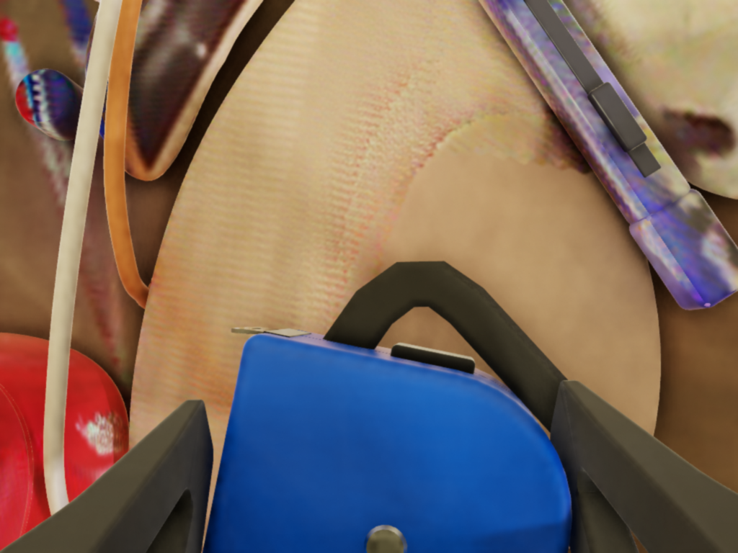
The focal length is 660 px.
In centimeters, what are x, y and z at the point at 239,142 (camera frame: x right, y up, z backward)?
(-3.5, 3.6, -17.8)

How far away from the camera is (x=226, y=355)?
17.3cm

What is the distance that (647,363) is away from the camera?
17.0cm

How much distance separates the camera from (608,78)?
16.3 centimetres

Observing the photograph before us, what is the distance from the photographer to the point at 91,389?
174 mm

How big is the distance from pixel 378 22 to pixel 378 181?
0.04m

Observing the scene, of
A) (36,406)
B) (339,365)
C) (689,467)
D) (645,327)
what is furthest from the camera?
(645,327)

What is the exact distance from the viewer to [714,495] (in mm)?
74

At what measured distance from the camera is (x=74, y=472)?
0.16m

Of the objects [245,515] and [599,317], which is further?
[599,317]

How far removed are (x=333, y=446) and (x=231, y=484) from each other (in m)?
0.02

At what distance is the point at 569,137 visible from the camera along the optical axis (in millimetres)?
176

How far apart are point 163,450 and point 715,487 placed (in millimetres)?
71

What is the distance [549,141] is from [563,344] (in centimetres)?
5.4

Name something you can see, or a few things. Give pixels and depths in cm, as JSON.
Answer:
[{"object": "orange cable", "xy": [125, 45], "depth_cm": 15.2}, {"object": "small rounded cylinder", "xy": [49, 96], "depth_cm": 18.4}, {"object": "white cable", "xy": [62, 300], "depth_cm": 11.8}]

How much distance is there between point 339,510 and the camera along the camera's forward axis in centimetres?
10.6

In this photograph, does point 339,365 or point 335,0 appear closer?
point 339,365

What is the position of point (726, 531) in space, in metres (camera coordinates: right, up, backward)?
(0.037, -0.026, -0.067)
